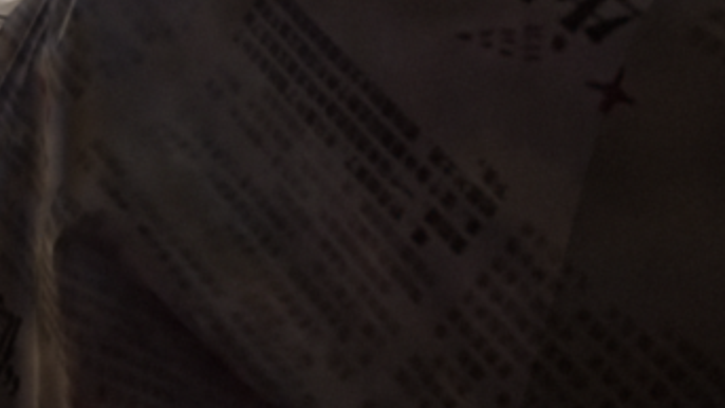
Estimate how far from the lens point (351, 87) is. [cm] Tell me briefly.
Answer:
The camera is separated from point (351, 87) by 21 cm.
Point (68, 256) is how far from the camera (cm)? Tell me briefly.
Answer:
In this image, the depth of point (68, 256) is roughly 21 cm.
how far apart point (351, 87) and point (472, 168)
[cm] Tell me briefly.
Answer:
Going straight from point (351, 87) to point (472, 168) covers 3 cm.
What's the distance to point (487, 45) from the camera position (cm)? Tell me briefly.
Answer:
The z-distance from the camera to point (487, 45) is 19 cm.
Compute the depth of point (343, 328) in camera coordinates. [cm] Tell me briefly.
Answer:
From the viewpoint of this photo, point (343, 328) is 21 cm away.
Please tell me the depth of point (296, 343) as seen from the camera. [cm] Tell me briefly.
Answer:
The distance between the lens and point (296, 343) is 20 cm.
